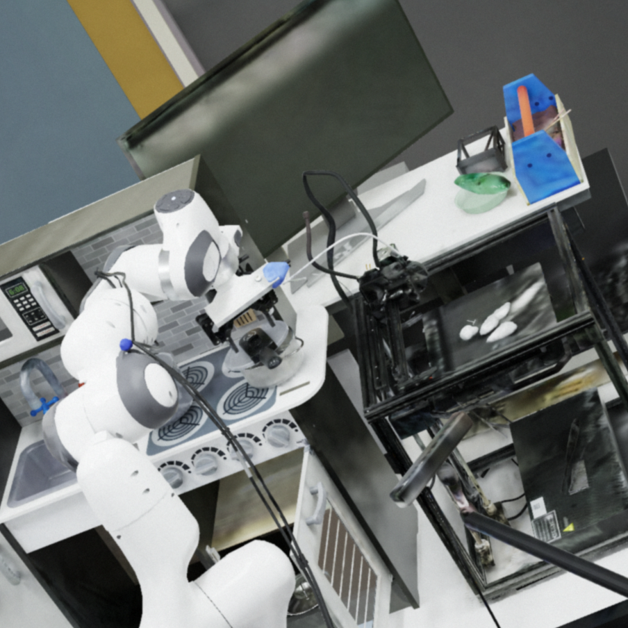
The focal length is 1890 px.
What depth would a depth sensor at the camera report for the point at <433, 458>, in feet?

9.0 ft

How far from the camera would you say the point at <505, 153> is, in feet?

12.0 ft

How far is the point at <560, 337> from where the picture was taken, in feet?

10.2 ft

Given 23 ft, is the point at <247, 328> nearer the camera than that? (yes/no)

yes

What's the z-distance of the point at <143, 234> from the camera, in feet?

11.1 ft

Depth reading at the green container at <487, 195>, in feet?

11.8 ft

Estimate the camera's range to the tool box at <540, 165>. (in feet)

11.3 ft

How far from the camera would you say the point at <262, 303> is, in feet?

10.7 ft

